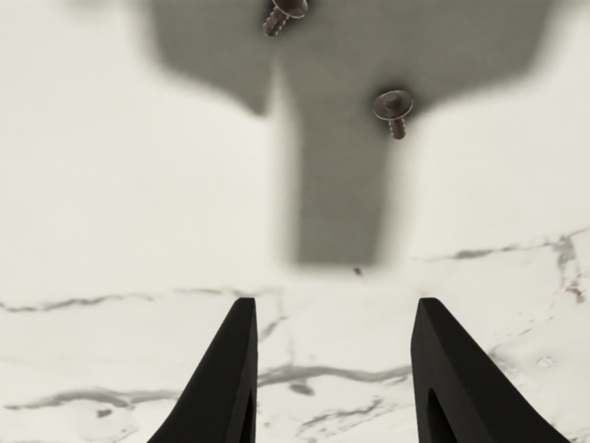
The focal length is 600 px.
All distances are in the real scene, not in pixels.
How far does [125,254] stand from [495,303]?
4.06 inches

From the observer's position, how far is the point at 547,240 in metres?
0.153

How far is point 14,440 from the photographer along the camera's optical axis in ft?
0.745

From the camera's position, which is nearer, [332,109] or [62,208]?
[332,109]

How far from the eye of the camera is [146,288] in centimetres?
16.8

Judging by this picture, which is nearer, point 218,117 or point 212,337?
point 218,117

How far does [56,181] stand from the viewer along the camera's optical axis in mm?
144

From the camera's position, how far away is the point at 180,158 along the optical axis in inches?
5.45

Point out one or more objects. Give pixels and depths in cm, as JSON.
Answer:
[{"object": "brown screw", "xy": [402, 103], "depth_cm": 12.2}]

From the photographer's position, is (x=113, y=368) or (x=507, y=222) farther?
(x=113, y=368)

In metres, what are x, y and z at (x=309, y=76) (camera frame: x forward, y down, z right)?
(0.124, -0.030, 0.003)

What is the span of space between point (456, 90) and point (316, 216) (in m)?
0.045

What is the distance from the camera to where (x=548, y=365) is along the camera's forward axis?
0.189 m

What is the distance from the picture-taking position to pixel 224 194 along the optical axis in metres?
0.145

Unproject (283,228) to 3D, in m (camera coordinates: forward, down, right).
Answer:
(0.152, 0.002, -0.003)

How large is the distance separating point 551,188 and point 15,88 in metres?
0.122

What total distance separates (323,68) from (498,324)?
9.7 centimetres

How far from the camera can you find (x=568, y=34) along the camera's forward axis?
11.7cm
